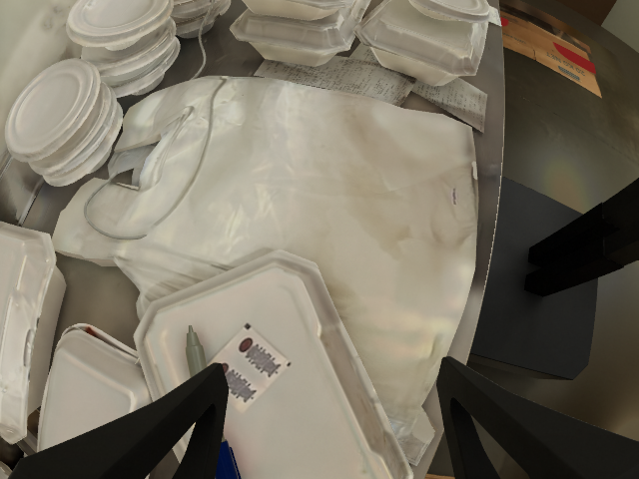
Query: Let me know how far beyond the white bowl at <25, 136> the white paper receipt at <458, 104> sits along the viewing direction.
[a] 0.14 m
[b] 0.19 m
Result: a
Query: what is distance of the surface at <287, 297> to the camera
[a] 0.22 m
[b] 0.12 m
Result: a
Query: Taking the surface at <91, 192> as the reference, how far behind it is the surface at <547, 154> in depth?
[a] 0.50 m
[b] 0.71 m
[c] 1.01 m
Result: c
